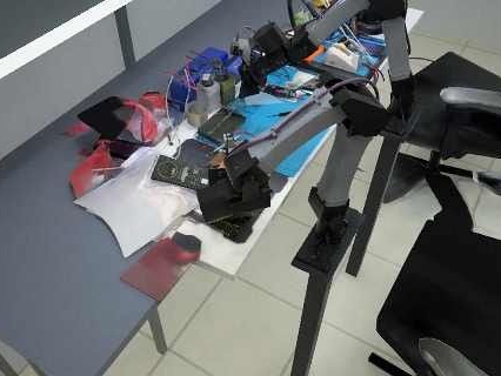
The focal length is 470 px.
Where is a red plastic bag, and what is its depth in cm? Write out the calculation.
Pixel: (87, 183)
Edges: (74, 191), (110, 153)
Apparent size = sqrt((110 - 74)^2 + (191 - 153)^2) = 52 px
Real size ≈ 14.9 cm
Depth = focal length * real size / apparent size = 470 * 14.9 / 52 = 134.7 cm
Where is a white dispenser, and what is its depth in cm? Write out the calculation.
Pixel: (349, 65)
Edges: (325, 52), (362, 64)
Apparent size = sqrt((362 - 325)^2 + (64 - 52)^2) = 39 px
Real size ≈ 12.9 cm
Depth = focal length * real size / apparent size = 470 * 12.9 / 39 = 155.5 cm
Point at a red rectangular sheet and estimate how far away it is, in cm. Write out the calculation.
Pixel: (171, 263)
Edges: (139, 290), (186, 235)
Apparent size = sqrt((186 - 139)^2 + (290 - 235)^2) = 72 px
Real size ≈ 17.7 cm
Depth = focal length * real size / apparent size = 470 * 17.7 / 72 = 115.5 cm
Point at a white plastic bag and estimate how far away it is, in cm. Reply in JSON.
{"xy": [147, 215], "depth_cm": 116.2}
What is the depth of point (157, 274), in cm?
107.5
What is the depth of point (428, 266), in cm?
148.2
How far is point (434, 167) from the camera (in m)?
2.41
